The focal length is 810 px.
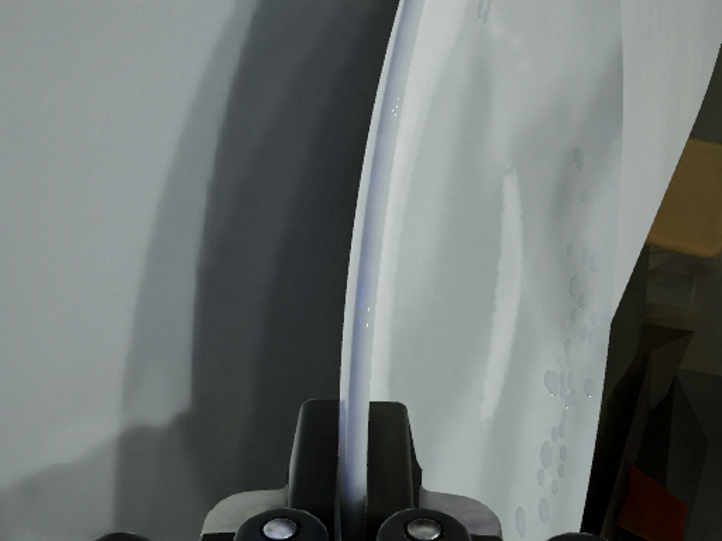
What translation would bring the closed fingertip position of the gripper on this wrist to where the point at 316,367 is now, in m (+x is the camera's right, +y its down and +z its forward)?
(-0.009, -0.010, 0.038)

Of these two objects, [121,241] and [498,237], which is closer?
[121,241]

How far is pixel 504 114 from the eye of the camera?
25.5 cm

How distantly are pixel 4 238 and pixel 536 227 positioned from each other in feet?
0.750

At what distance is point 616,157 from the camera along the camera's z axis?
0.341 meters

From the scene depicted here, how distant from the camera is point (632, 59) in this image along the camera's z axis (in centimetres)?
47.5

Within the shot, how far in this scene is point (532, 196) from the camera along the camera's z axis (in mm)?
297

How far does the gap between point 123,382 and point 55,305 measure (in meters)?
0.020

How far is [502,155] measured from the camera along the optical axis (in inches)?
10.15

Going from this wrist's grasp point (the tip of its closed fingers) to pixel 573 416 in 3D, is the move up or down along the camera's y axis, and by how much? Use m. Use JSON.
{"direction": "down", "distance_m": 0.028}

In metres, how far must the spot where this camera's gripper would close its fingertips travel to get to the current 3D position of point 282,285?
0.039

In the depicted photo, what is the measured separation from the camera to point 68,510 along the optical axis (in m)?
0.124

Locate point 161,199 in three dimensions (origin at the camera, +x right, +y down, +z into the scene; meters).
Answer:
(-0.033, -0.012, 0.133)

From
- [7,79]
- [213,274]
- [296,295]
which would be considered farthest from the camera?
[296,295]

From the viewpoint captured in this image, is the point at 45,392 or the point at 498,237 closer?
the point at 45,392

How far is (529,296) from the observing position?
1.007 ft

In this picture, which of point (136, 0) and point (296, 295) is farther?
point (296, 295)

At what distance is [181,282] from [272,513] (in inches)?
1.94

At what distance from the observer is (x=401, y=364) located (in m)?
0.190

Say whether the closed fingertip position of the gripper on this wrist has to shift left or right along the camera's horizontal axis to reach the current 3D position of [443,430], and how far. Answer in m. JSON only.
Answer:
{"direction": "right", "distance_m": 0.024}

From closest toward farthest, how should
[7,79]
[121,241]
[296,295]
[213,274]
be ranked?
1. [7,79]
2. [121,241]
3. [213,274]
4. [296,295]

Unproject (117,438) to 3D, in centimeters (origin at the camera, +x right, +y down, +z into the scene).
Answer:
(-3.9, 2.7, 13.1)

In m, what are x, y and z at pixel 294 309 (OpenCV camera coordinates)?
(-0.014, 0.008, 0.174)

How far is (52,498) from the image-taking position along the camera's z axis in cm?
12.0

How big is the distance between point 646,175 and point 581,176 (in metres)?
0.273

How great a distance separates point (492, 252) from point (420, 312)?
6.1 centimetres

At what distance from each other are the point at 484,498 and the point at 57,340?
0.185m
